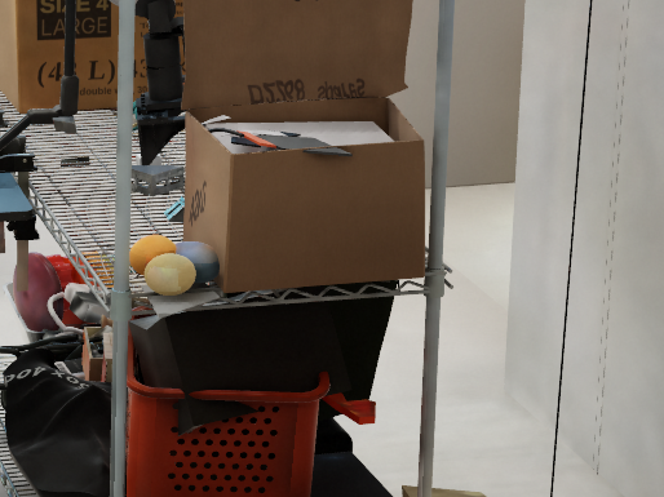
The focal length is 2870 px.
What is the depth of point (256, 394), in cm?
427.1
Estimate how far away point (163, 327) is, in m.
4.28
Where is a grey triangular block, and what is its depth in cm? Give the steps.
Location: (166, 172)
Edges: (134, 180), (183, 180)
Apparent size = 183 - 134 = 49 px
True size ≈ 8.3 cm
Depth = focal length * true size / apparent size = 2870 * 8.3 / 49 = 486.1 cm
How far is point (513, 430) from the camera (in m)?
5.61
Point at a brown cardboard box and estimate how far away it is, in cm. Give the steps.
Location: (322, 21)
Edges: (184, 129), (411, 125)
Apparent size = sqrt((411 - 184)^2 + (129 - 125)^2) = 227 px
True size ≈ 34.4 cm
Depth = focal length * true size / apparent size = 2870 * 34.4 / 227 = 434.9 cm
